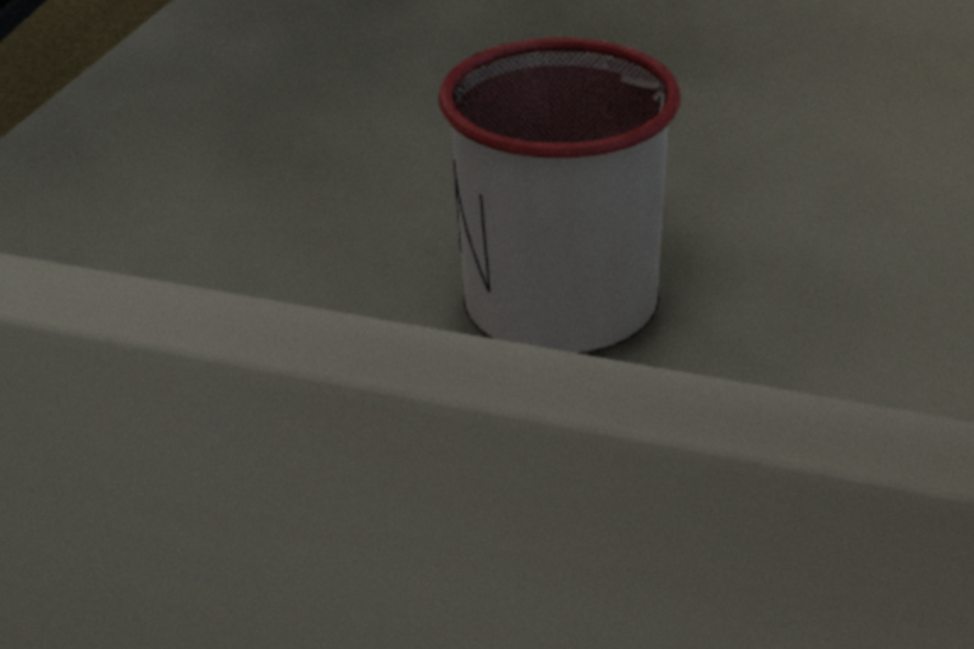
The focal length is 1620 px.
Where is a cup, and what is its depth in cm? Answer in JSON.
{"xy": [522, 175], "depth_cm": 59.1}
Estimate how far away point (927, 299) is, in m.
0.67
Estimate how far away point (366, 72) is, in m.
0.84
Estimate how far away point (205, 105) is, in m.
0.81
